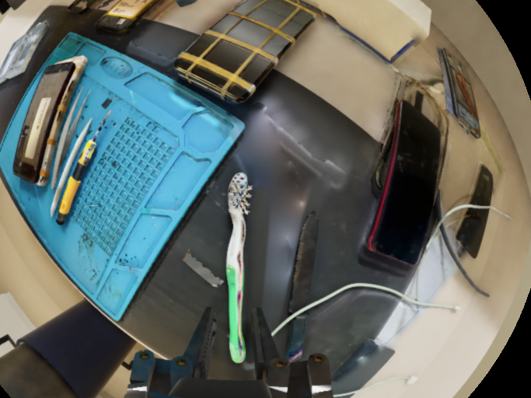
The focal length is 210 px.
How far in front of the tool tip does the spot at pixel (145, 192) sit along the tool axis, ignoring sideways offset (inches)? Round it. Looking down the gripper's axis, the fingertips are behind the spot at pixel (145, 192) by 1 inch.
I need the offset from my fingertips to the green white toothbrush along my own left/right, up/down and forward/back axes. I need it in inches. Round it. The gripper-frame move from the fingertips to the green white toothbrush is 0 inches to the left, 2 inches up and 1 inch forward.
What left/right and up/down correction puts the red edged phone @ (420, 157) dead ahead of the jaws (inches)? Round it. To line the gripper up with the red edged phone @ (420, 157), it should move 8 inches to the right and 5 inches up.
Is the robot's tool lined up with the spot at pixel (218, 252), allowing 0.9 inches of error? no
What is the depth value of the red edged phone @ (420, 157) (inches)? Round it. The distance between the camera and the red edged phone @ (420, 157) comes out to 6 inches.
